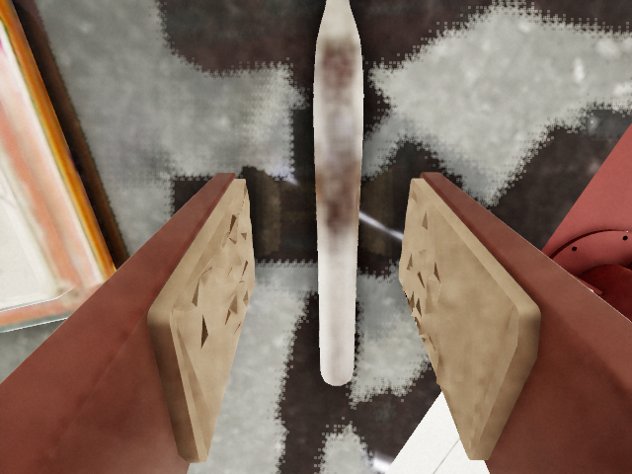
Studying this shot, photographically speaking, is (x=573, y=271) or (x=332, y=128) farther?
(x=573, y=271)

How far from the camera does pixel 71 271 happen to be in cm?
7.4

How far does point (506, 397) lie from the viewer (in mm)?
35

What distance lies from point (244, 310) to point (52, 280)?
4.0 cm

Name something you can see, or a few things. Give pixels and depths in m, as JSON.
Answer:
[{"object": "metal tweezers", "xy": [329, 105], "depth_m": 0.064}]

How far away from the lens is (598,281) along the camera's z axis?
0.581 m

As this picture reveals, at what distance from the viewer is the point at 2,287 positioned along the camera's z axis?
0.069m

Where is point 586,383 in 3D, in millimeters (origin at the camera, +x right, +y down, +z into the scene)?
(20, 11, 26)

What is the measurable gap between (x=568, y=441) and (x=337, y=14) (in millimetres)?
68

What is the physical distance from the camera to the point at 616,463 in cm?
2.3

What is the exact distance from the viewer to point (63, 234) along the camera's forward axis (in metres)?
0.073

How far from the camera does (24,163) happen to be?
68 millimetres

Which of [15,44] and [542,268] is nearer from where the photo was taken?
[542,268]

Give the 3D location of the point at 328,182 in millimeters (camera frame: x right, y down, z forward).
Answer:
(2, -11, 68)

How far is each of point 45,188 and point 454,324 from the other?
7.9 cm

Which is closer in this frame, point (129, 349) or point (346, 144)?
point (129, 349)

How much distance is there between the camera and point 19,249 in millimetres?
67

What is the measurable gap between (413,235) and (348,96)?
0.028 meters
